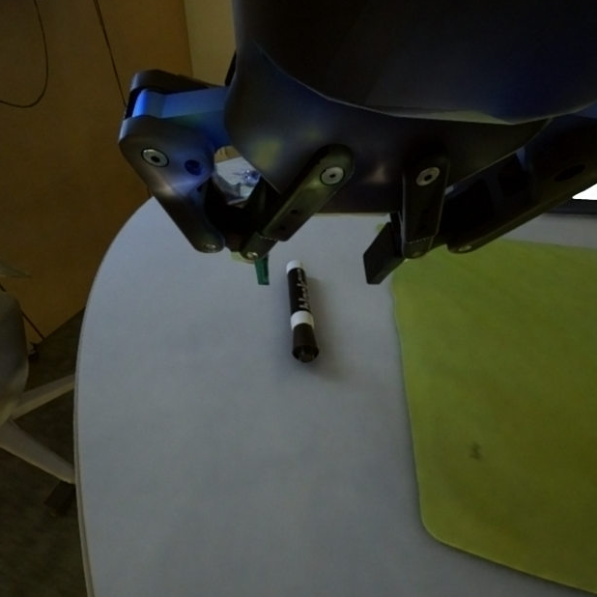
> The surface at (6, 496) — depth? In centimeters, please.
Roughly 59.9 cm.
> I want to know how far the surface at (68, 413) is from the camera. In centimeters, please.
It's 77.3 cm away.
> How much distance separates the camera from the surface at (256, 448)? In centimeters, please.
Looks like 14.2 cm.
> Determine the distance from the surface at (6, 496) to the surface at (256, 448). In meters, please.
About 1.002 m.
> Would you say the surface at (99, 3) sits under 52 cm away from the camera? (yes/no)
no
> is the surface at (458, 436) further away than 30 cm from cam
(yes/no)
no
